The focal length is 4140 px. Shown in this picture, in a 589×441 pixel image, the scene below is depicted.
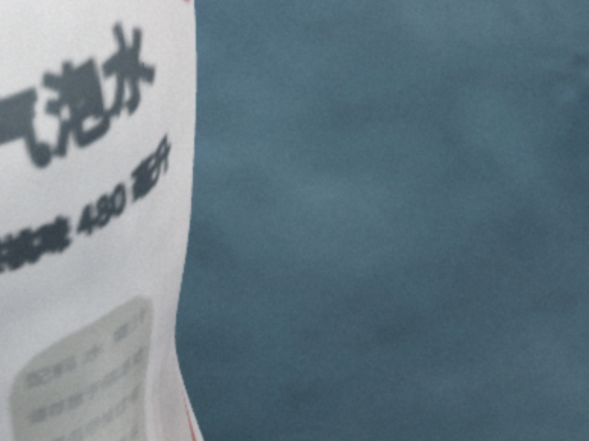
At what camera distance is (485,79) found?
0.705m

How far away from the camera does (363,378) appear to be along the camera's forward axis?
0.656 metres

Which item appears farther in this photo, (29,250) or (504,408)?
(504,408)

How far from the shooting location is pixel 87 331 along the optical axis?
515mm

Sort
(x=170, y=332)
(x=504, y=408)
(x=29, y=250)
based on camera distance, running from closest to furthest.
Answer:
(x=29, y=250)
(x=170, y=332)
(x=504, y=408)

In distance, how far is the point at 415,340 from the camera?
2.169 feet

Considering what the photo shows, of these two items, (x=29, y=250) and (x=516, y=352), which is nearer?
(x=29, y=250)

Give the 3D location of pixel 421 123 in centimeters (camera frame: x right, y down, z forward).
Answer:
(2.1, -1.6, 69.8)

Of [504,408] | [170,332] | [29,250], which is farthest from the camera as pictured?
[504,408]

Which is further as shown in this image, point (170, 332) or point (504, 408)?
point (504, 408)

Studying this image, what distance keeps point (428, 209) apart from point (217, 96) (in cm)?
4.6

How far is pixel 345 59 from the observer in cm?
71.1

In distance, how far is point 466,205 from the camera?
0.683m

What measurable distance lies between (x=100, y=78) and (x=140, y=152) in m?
0.015

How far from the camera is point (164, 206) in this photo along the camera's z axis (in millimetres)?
515

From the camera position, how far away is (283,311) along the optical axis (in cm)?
66.8

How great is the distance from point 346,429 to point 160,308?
124mm

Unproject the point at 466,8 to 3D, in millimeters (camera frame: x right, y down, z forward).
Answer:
(30, -37, 719)

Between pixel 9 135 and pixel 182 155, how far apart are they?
0.036 meters

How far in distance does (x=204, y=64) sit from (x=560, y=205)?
0.071 meters

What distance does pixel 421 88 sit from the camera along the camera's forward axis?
705mm

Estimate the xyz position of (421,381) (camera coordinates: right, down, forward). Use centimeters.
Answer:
(2.0, 2.5, 65.5)

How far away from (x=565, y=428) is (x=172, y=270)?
0.440 ft
